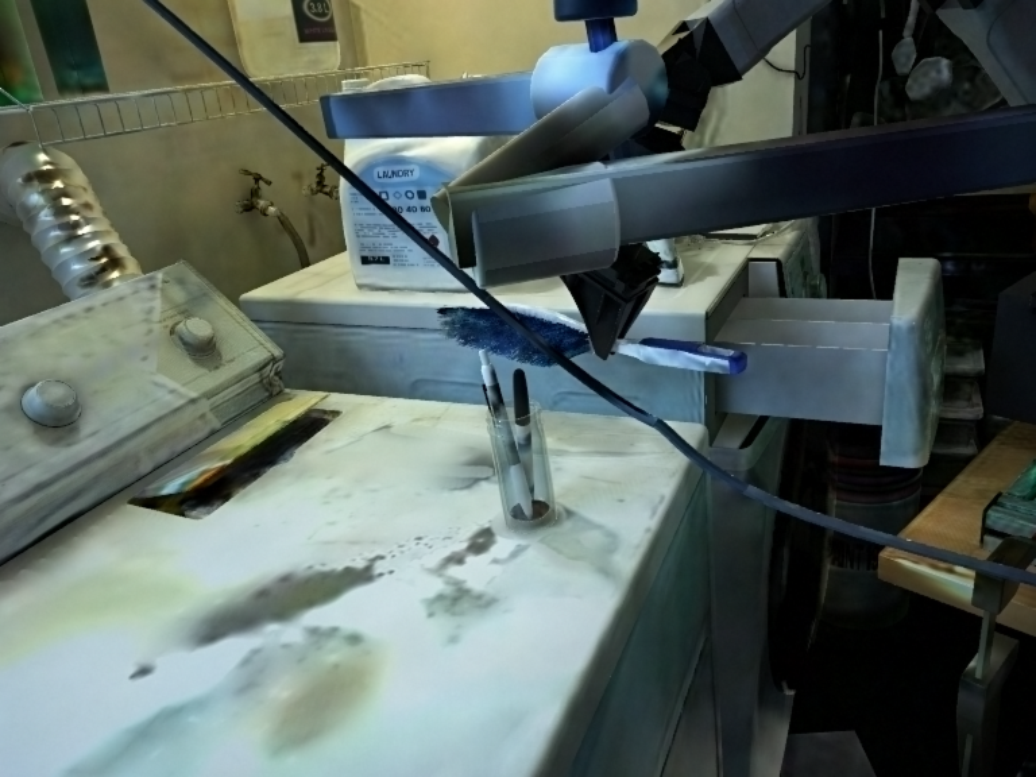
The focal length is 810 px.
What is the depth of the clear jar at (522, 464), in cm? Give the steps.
Real span ≈ 4.4 cm
Opposite edges: (495, 469), (550, 461)
Apparent span = √((550 - 495)² + (469 - 461)²) = 56 px
Distance from the camera = focal length × real span / apparent span = 810 × 4.4 / 56 = 63.6 cm
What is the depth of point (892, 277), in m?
2.157
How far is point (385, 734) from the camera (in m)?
0.476
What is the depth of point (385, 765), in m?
0.454
